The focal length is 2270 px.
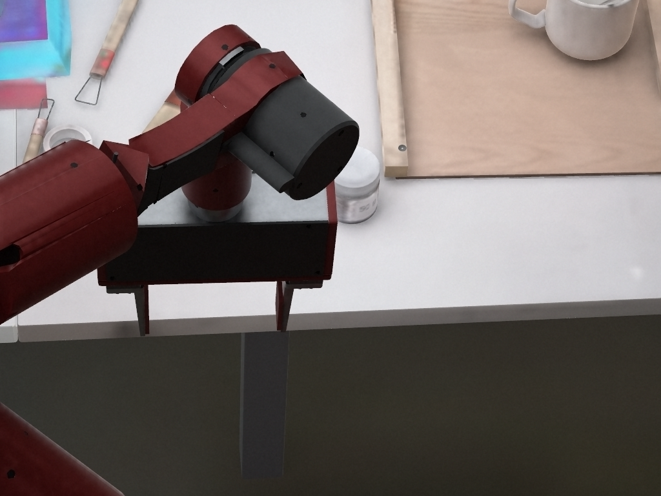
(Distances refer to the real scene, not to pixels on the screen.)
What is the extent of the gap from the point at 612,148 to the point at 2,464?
0.99m

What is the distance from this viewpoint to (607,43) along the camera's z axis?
2.15m

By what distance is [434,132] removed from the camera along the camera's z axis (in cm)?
212.2

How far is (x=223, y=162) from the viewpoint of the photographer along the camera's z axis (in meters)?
1.36

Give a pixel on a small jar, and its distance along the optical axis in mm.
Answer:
(368, 203), 2040 mm

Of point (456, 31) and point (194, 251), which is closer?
point (194, 251)

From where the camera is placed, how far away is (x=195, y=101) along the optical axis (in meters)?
1.37

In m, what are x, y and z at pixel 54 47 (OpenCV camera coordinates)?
(-0.262, -0.190, 2.156)

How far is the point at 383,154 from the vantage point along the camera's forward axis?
2.09 m

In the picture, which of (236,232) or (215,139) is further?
(236,232)

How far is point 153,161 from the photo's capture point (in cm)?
129.6

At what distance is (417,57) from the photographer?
2.18m

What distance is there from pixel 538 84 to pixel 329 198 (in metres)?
0.69

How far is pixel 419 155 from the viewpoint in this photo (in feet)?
6.90

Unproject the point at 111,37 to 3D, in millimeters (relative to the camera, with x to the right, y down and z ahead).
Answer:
(-209, -201, 2172)

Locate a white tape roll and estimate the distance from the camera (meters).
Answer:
[48, 139], 2.086 meters

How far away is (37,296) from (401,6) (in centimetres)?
104.7

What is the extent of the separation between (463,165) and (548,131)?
0.305 feet
